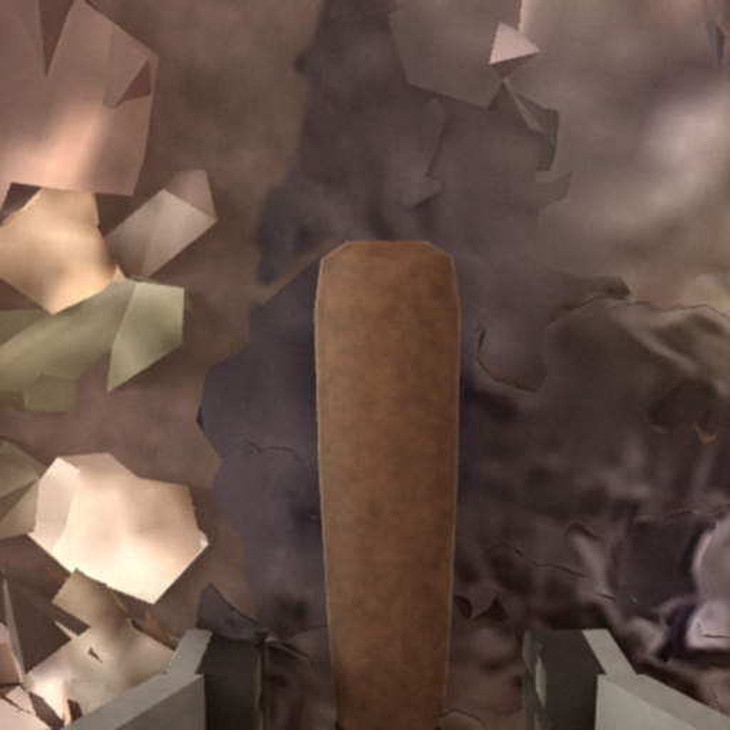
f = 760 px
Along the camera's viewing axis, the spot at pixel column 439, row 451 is 0.13 m out.
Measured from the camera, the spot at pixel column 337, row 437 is 0.13 m away.
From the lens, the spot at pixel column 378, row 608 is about 0.13 m away.
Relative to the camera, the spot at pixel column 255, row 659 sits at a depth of 0.13 m.
